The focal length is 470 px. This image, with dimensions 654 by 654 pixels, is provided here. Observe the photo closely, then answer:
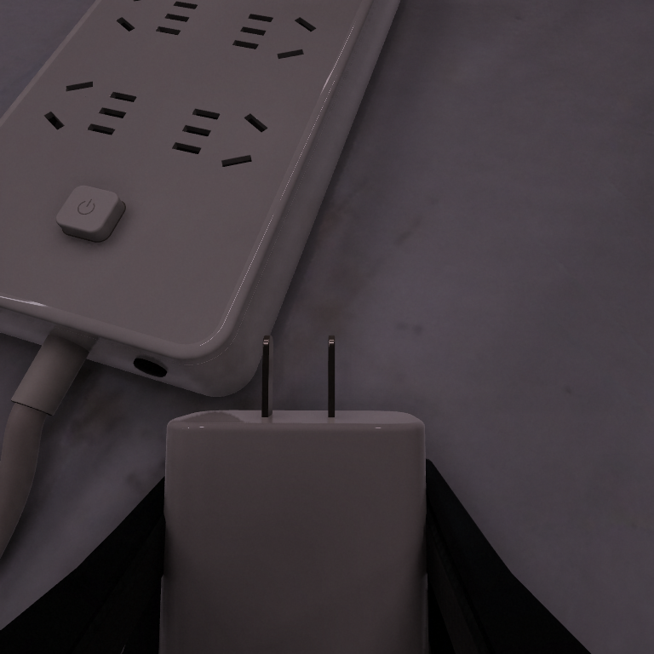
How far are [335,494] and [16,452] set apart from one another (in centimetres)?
7.7

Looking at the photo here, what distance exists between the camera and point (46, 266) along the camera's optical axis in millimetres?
107

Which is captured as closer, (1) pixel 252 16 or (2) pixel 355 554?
(2) pixel 355 554

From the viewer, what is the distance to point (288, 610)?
0.076m

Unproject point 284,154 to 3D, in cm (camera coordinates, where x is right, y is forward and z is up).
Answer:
(-1.1, 11.9, 4.4)

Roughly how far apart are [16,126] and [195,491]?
0.373ft

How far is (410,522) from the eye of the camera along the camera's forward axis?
7.8 centimetres

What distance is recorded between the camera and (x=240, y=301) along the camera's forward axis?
10.2 cm

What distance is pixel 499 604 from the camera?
0.063 m

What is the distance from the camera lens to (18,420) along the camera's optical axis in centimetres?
10.5

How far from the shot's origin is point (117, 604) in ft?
0.209

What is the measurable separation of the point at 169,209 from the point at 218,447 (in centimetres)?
6.3

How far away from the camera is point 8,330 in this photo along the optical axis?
0.125m

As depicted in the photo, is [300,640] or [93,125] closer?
[300,640]

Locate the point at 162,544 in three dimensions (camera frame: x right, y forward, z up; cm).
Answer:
(-2.8, 7.9, -3.7)

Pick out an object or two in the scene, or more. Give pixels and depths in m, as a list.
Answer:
- white wall charger plug (306, 538): 0.077 m

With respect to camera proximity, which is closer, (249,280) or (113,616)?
(113,616)
